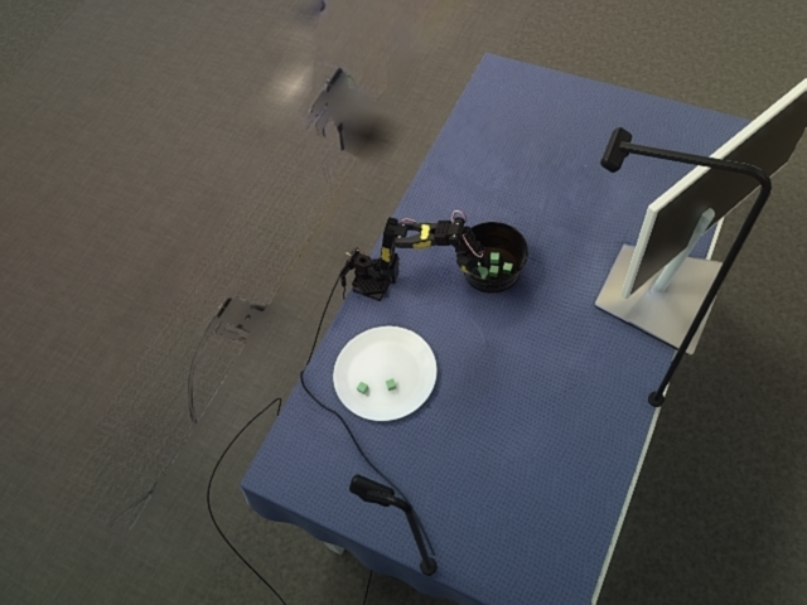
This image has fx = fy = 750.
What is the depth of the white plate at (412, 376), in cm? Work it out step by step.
True size ≈ 24.7 cm
Opposite edges: (332, 373), (435, 373)
Apparent size = 435 − 332 = 103 px
Distance from the camera = focal length × true size / apparent size = 750 × 24.7 / 103 = 179.9 cm
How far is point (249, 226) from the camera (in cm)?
297.1
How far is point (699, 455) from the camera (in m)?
2.362
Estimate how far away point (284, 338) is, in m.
2.708
